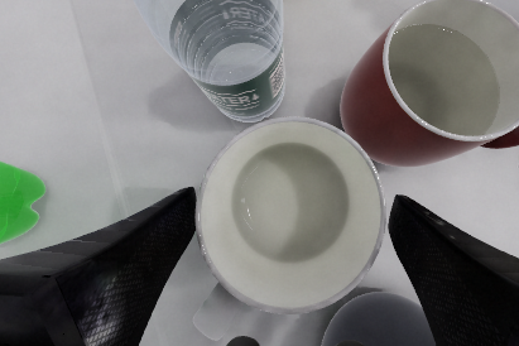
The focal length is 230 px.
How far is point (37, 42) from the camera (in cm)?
21.0
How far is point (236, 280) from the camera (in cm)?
10.3
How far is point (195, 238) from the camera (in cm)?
18.3
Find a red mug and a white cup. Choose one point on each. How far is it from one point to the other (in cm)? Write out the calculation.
Red mug: pixel (433, 70), depth ≈ 14.3 cm
White cup: pixel (287, 179), depth ≈ 18.6 cm
Offset across the image ≈ 11.6 cm
Depth offset = 18.6 - 14.3 = 4.3 cm
Total distance = √(offset across the image² + depth offset²) = √(11.6² + 4.3²) = 12.4 cm
